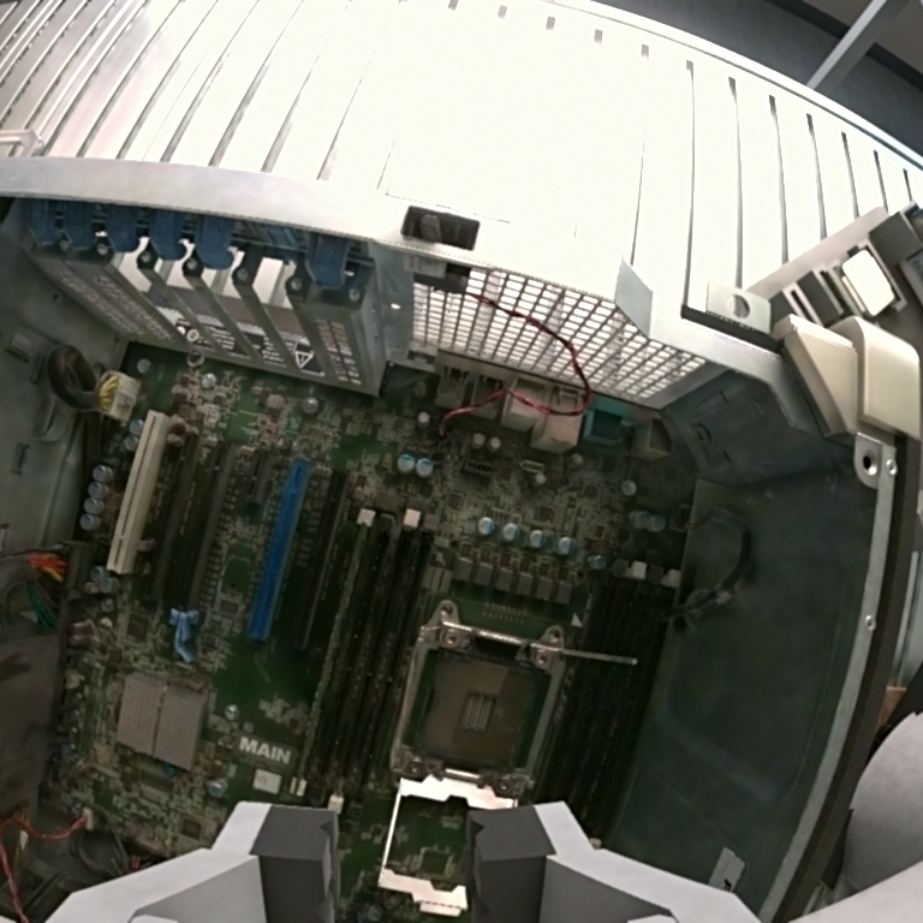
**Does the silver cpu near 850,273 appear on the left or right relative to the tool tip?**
right

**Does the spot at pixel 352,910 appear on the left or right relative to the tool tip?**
left

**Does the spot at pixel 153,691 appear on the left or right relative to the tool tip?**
left

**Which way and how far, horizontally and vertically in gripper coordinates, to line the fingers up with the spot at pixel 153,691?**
12.8 centimetres to the left; 4.0 centimetres down

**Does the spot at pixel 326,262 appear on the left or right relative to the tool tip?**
left

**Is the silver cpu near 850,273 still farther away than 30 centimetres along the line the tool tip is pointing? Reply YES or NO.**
NO

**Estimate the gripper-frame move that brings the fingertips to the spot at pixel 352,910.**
2.7 centimetres to the left; 16.5 centimetres down; 18.5 centimetres forward

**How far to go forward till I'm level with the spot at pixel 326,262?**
8.7 centimetres

